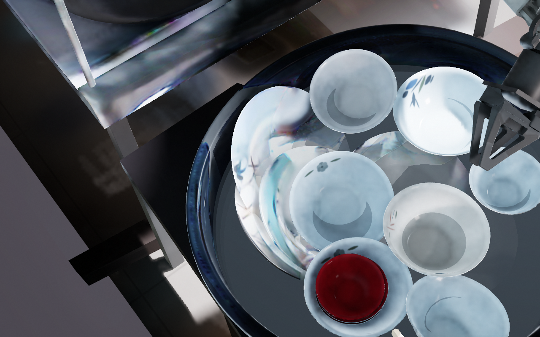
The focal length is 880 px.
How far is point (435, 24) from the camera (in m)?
2.462
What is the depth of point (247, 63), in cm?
244.6
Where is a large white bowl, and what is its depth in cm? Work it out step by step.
Pixel: (433, 124)
Edges: (425, 151), (447, 66)
Apparent span = sqrt((447 - 425)^2 + (151 - 66)^2) = 88 px
Real span ≈ 13.9 cm
Depth = focal length * real span / apparent span = 880 * 13.9 / 88 = 139.0 cm
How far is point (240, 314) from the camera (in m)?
1.156
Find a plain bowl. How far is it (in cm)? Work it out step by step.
Pixel: (362, 77)
Edges: (313, 111), (393, 71)
Apparent span = sqrt((393 - 313)^2 + (111 - 71)^2) = 89 px
Real span ≈ 13.6 cm
Depth = focal length * real span / apparent span = 880 * 13.6 / 89 = 134.5 cm
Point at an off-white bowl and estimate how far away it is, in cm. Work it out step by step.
Pixel: (433, 200)
Edges: (387, 205), (485, 254)
Apparent span = sqrt((485 - 387)^2 + (254 - 205)^2) = 110 px
Real span ≈ 15.0 cm
Depth = focal length * real span / apparent span = 880 * 15.0 / 110 = 120.0 cm
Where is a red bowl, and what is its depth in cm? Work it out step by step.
Pixel: (352, 274)
Edges: (315, 286), (384, 286)
Apparent span = 384 - 315 = 69 px
Real span ≈ 9.4 cm
Depth = focal length * real span / apparent span = 880 * 9.4 / 69 = 119.9 cm
